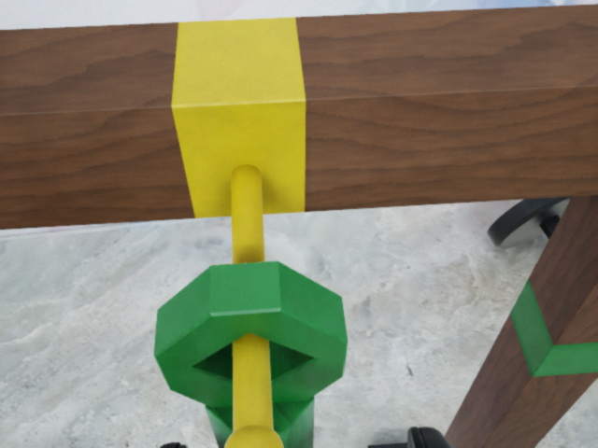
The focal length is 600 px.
Query: In terms of depth, which comes first from the camera: the surface at <117, 400> or the surface at <9, 37>?
Result: The surface at <9, 37>.
Query: What distance is the surface at <141, 198> from the camera at? No need to be exact. Don't use digits.
Result: Four inches.
Query: Please tell me the depth of the surface at <386, 399> as seen from the camera. No need to be exact. Don't use digits.
Result: Sixteen inches.
Query: In terms of distance to the camera, which is greater: the surface at <479, 388> or the surface at <284, 183>?
Result: The surface at <479, 388>.
